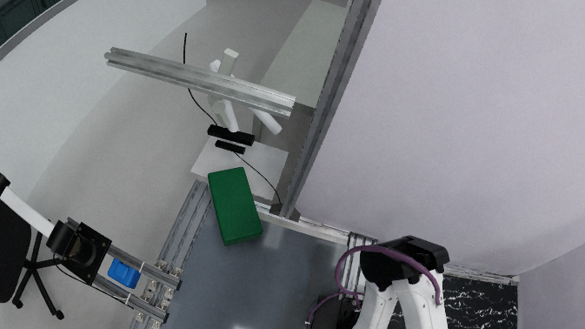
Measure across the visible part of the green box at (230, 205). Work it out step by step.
Physical size ≈ 10.9 cm
Edges: (214, 210), (253, 200)
Size in the image = √((253 - 214)² + (210 - 200)²) = 40 px
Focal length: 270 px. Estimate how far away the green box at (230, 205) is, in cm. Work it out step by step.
Depth = focal length × physical size / size in the image = 270 × 10.9 / 40 = 73.6 cm
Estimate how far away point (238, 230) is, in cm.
65.3
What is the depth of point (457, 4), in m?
0.242
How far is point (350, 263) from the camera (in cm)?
71.7
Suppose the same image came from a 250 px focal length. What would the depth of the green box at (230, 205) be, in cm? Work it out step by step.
Depth = focal length × physical size / size in the image = 250 × 10.9 / 40 = 68.1 cm
